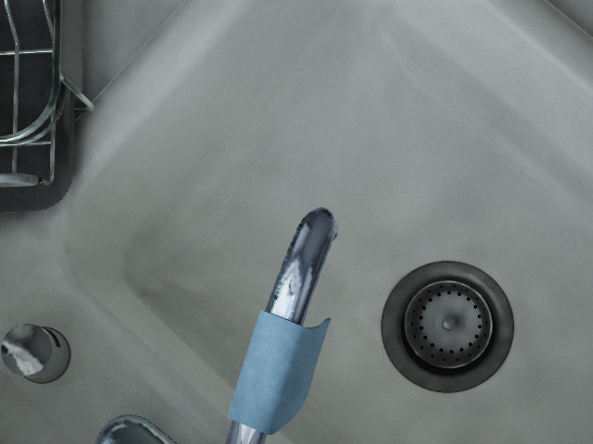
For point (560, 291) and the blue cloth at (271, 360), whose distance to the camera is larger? Point (560, 291).
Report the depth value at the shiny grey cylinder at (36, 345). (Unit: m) 1.29 m.
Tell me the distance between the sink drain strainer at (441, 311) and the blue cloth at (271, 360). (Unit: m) 0.38 m.
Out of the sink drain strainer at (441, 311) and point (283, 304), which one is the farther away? The sink drain strainer at (441, 311).
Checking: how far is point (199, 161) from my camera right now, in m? 1.50 m.
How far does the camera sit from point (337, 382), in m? 1.50 m.
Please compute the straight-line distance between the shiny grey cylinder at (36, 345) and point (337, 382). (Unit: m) 0.32 m.
